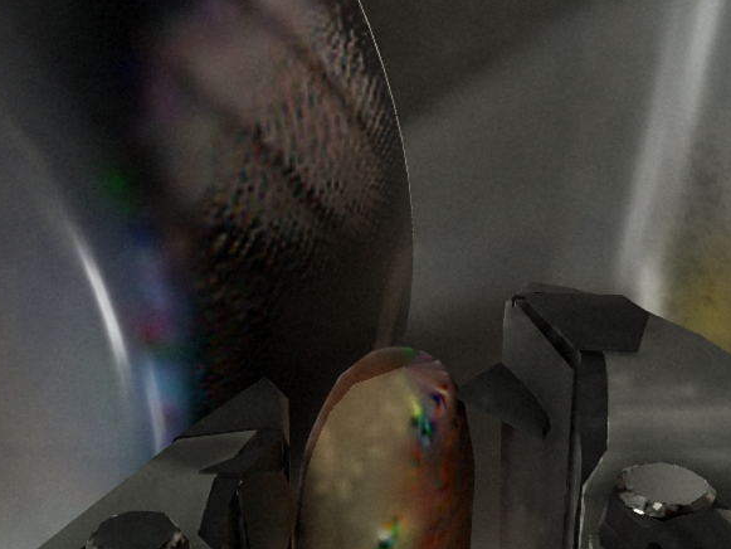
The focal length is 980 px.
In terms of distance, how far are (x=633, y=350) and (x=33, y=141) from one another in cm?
7.0

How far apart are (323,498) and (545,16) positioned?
20.2cm

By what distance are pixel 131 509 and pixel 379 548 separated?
2.7cm

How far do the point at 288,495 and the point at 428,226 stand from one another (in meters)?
0.20

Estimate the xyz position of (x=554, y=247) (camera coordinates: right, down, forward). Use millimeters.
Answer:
(66, -9, 337)

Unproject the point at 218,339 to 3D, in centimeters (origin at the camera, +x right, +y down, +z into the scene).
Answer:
(-1.9, 0.8, 12.6)

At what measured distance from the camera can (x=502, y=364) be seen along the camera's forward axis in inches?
4.28

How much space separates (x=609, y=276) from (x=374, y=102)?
0.23m

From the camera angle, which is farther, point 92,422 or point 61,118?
point 92,422

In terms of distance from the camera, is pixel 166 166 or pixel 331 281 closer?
pixel 166 166

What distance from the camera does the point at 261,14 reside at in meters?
0.12

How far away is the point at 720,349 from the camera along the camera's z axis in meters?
0.09

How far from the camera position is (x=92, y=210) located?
115 millimetres

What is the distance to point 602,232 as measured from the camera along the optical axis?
337 millimetres

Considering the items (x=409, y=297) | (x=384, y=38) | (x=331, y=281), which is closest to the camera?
(x=331, y=281)

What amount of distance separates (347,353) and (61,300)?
0.140 feet

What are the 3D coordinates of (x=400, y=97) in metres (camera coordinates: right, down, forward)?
(0.010, -0.049, 0.269)

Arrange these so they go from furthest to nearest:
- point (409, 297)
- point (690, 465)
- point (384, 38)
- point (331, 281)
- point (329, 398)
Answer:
point (384, 38) → point (409, 297) → point (331, 281) → point (329, 398) → point (690, 465)

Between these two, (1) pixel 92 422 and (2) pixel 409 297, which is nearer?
(1) pixel 92 422

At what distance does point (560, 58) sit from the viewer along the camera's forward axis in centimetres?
28.8

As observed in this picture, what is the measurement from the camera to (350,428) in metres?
0.10

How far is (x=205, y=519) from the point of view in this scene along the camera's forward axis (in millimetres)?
98

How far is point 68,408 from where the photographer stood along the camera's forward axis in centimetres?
13.8
